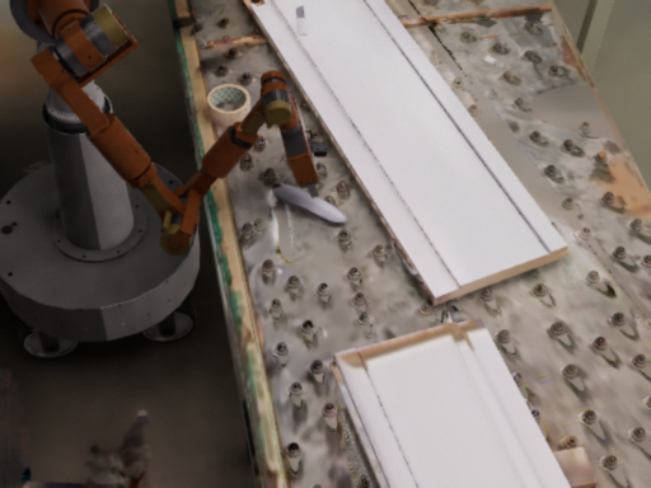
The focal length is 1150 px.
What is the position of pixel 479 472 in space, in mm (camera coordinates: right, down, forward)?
(261, 385, 1940)

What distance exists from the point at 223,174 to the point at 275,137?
31.4 centimetres

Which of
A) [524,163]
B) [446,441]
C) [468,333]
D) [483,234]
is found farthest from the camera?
[524,163]

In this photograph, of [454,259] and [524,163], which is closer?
[454,259]

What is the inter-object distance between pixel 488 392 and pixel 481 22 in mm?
1082

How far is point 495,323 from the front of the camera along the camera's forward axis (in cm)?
220.3

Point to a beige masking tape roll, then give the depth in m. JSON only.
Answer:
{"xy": [226, 93], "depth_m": 2.549}

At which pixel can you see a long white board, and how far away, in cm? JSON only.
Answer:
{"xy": [384, 73], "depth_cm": 256.3}

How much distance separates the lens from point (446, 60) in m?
2.678

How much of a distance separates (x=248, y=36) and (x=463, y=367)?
41.29 inches

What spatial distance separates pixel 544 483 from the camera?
193.9 centimetres

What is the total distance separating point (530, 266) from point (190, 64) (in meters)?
0.936

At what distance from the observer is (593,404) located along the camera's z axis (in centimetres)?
209.4

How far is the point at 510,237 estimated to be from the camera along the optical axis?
89.33 inches

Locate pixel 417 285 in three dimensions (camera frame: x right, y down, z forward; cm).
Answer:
(18.1, 8.1, 225.6)

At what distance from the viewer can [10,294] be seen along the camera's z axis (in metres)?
2.934

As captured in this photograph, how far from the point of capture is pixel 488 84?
263.0cm

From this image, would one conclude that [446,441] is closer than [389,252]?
Yes

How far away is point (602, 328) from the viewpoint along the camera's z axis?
2.203 metres
